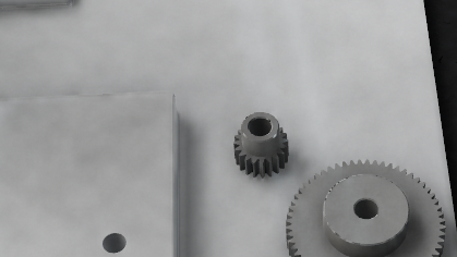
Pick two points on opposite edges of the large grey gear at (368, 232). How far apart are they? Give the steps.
True size ≈ 6.2 cm
Opposite edges: (285, 221), (443, 243)
Size in pixels = √((443 - 285)² + (243 - 221)²) = 160 px
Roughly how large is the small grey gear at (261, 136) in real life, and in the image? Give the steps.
True size ≈ 2.7 cm
Opposite edges: (261, 112), (261, 177)
Size in pixels = 177 - 112 = 65 px
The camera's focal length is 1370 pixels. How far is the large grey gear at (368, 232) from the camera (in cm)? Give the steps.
Depth = focal length · true size / size in pixels = 1370 · 6.2 / 160 = 53.1 cm
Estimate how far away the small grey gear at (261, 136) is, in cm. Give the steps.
Depth = focal length · true size / size in pixels = 1370 · 2.7 / 65 = 56.9 cm
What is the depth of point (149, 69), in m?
0.599
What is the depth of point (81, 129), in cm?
56.3
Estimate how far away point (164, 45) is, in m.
0.607
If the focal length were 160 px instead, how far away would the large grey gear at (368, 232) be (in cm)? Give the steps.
Depth = focal length · true size / size in pixels = 160 · 6.2 / 160 = 6.2 cm
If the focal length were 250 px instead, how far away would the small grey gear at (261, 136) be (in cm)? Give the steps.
Depth = focal length · true size / size in pixels = 250 · 2.7 / 65 = 10.4 cm
